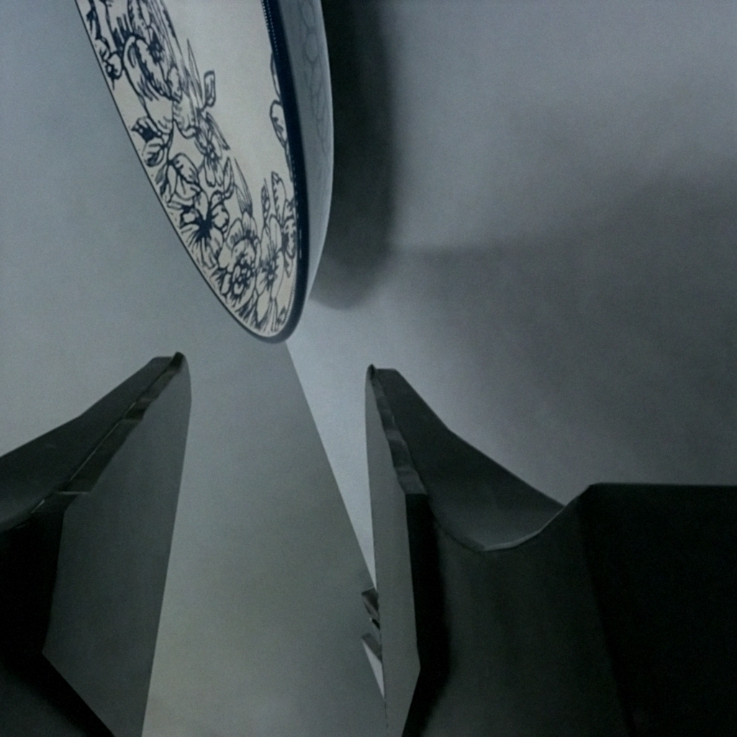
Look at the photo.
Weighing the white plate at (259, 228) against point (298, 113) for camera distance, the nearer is point (298, 113).
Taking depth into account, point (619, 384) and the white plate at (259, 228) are 151 millimetres apart.
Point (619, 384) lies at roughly 140 millimetres from the camera.
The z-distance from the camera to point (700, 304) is 114 millimetres.
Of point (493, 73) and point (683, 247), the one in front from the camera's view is point (683, 247).
